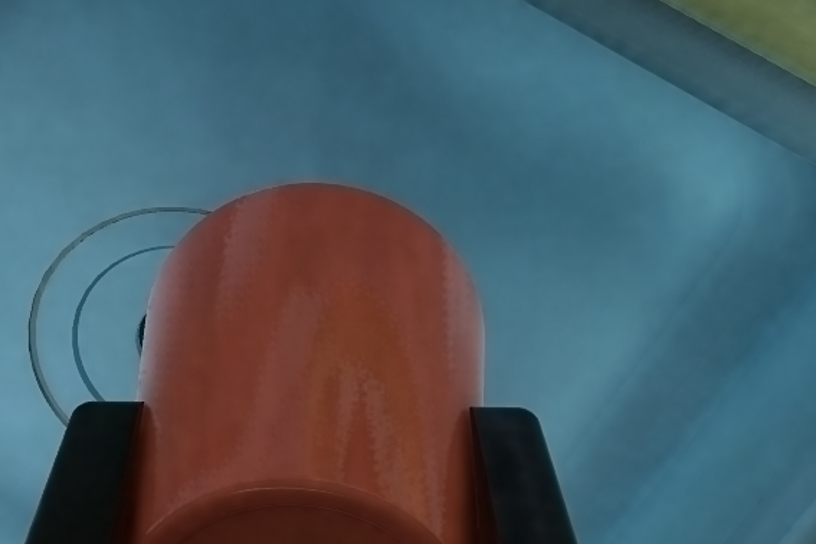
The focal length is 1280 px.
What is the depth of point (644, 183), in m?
0.232
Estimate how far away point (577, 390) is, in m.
0.249
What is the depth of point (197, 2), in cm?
22.1
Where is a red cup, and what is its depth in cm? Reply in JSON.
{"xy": [265, 422], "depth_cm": 10.9}
